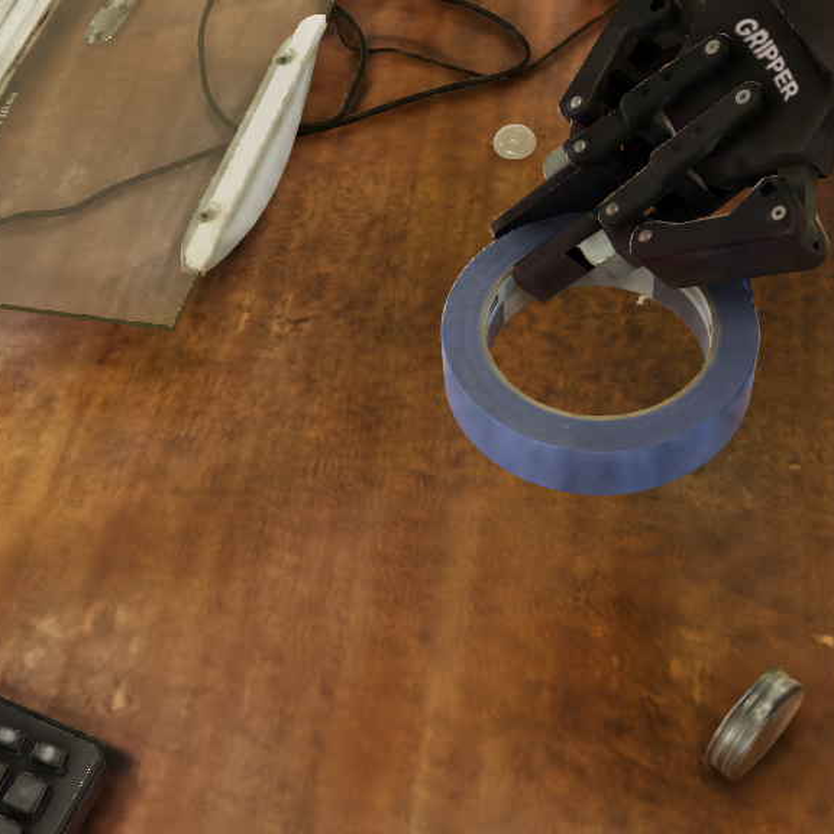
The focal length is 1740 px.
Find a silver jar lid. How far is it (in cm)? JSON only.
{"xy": [769, 707], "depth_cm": 61.8}
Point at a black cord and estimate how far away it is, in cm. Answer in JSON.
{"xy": [527, 49], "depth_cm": 92.5}
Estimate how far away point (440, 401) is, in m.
0.79
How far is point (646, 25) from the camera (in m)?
0.62
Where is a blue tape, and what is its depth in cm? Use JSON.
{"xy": [519, 427], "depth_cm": 58.7}
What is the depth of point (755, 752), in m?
0.64
